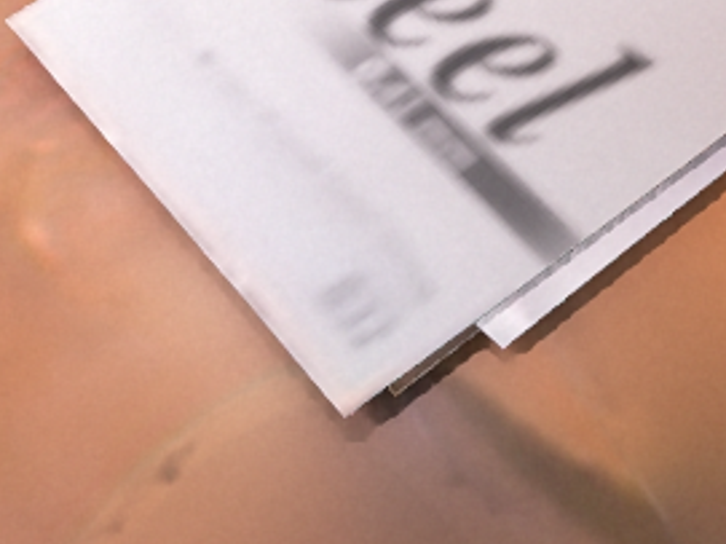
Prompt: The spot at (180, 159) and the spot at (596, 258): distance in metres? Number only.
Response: 0.076

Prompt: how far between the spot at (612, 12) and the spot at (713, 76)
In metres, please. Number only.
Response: 0.022

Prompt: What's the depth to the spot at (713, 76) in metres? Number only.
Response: 0.213

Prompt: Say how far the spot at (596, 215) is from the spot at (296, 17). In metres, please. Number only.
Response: 0.069

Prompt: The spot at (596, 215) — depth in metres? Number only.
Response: 0.205

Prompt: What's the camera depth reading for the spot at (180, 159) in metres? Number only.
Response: 0.216

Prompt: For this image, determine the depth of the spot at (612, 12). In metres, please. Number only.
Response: 0.220

